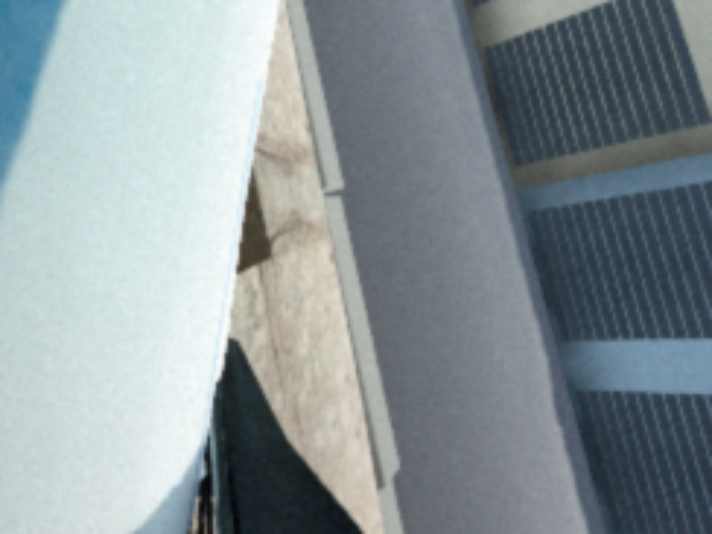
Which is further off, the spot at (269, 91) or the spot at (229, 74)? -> spot at (269, 91)
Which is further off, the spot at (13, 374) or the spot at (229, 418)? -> spot at (229, 418)
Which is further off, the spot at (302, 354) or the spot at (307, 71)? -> spot at (307, 71)
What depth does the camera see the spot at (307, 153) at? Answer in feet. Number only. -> 5.0
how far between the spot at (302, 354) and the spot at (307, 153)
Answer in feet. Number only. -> 2.2
